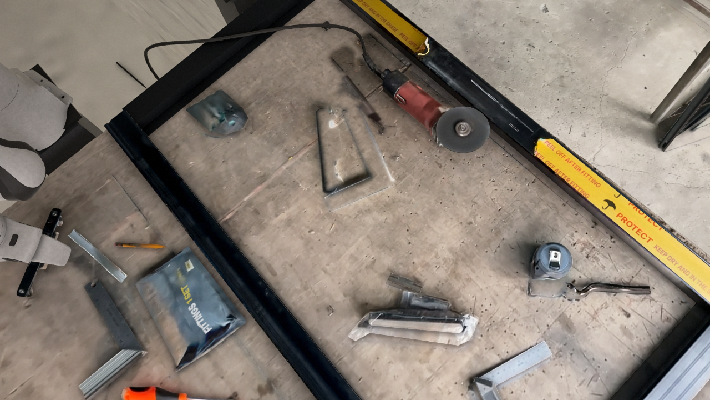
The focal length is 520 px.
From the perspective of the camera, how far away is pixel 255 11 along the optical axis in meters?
1.218

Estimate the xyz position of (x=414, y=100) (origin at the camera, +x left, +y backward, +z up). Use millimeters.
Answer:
(-120, -1063, 201)

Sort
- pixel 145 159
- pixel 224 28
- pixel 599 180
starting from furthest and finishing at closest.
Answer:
pixel 224 28 > pixel 145 159 > pixel 599 180

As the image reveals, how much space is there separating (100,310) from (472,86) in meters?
0.874

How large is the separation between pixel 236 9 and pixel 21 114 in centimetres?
53.9

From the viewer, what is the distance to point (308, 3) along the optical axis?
4.073 ft

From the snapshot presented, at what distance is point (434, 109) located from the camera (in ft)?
3.438

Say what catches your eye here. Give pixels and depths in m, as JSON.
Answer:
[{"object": "black handle", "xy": [25, 291], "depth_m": 1.043}, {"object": "large steel square", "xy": [120, 327], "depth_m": 1.017}, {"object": "red angle grinder", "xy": [444, 121], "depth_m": 1.020}, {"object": "tape measure", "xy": [553, 259], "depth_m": 0.939}]

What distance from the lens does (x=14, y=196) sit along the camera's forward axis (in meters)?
0.870

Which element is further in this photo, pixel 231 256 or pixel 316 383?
pixel 231 256

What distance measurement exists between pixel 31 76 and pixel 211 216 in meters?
0.614

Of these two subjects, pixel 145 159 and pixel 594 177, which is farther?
pixel 145 159

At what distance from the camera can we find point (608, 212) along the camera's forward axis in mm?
966

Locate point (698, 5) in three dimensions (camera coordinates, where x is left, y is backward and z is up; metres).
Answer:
(-1.109, -1.694, 0.627)

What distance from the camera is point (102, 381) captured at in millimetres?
979

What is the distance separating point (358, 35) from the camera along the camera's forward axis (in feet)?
3.782

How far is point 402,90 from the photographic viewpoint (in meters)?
1.075

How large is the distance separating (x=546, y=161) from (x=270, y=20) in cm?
69.5
